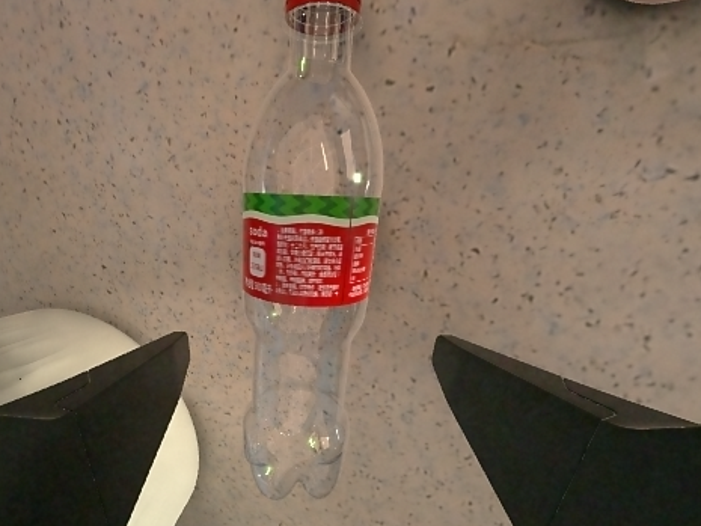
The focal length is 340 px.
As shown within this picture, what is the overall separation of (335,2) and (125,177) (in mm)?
154

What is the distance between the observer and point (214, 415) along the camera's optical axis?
0.223 metres

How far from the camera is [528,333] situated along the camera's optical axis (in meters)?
0.197

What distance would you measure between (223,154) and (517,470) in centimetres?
19.3

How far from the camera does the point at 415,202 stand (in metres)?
0.190

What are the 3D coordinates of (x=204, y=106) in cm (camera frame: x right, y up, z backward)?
(-8.6, 8.5, -18.9)

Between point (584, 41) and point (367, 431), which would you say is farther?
point (367, 431)

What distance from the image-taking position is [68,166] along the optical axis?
20.0cm

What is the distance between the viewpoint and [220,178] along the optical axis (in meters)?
0.195

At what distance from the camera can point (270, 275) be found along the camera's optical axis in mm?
137

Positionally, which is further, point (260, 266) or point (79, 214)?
point (79, 214)

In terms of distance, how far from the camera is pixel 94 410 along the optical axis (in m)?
0.049

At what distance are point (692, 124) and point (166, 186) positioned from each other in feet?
0.811

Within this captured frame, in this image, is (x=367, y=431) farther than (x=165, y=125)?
Yes

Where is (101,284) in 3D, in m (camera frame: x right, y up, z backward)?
(-0.185, -0.016, -0.213)

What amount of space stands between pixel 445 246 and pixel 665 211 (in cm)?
8.6

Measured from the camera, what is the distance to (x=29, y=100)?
0.195 m

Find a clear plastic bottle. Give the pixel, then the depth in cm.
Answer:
(303, 296), 13.7 cm
